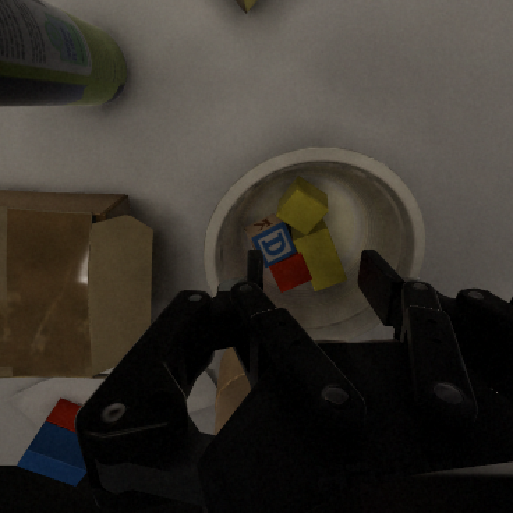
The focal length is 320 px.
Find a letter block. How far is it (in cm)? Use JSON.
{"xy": [266, 229], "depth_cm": 24.1}
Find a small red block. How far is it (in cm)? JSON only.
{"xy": [293, 269], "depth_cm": 25.3}
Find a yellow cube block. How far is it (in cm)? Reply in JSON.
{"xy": [301, 197], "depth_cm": 22.6}
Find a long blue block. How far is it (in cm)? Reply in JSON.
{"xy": [69, 464], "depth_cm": 30.1}
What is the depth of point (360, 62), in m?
0.231
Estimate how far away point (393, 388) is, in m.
0.080
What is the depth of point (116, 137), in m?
0.246
